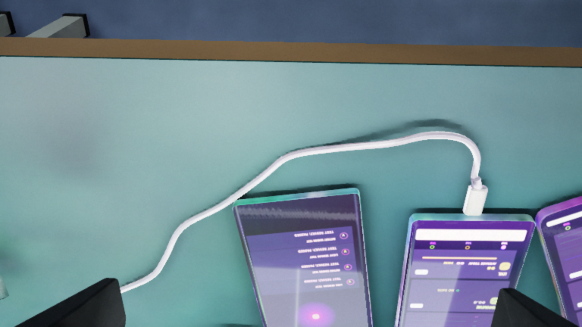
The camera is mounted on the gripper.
Is the smartphone at pixel <330, 288> sitting left or right of the fingertips? Use a full sentence.
Relative to the end effector, the smartphone at pixel <330, 288> falls on the right.
Figure out the three-component gripper-frame offset to pixel <82, 66>. Use a full sentence.
Relative to the gripper's fingertips, pixel <82, 66> is positioned 12 centimeters left, 2 centimeters up and 14 centimeters forward.
In a straight line, how far is the white charging cable from the fingertips? Use a full sentence.
The separation between the fingertips and the white charging cable measures 18 centimeters.
left or right to line up w/ pixel <552, 195>? Use a full sentence.
From the hand's current position, pixel <552, 195> is to the right.
How far forward must the end effector still travel before its fingertips come level with the smartphone at pixel <330, 288>? Use a full sentence.
The forward offset of the smartphone at pixel <330, 288> from the gripper's fingertips along the approach axis is 15 centimeters.
